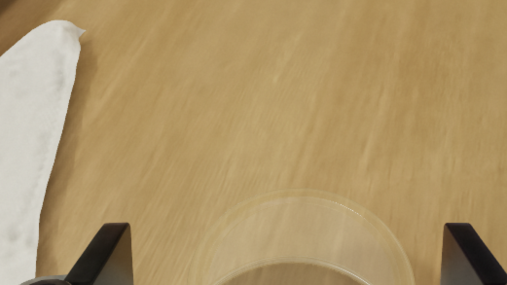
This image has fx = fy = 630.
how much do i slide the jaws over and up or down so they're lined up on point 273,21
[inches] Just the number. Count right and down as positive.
(-0.2, -1.9)
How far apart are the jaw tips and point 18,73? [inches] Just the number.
7.0
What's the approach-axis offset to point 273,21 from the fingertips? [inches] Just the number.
6.7
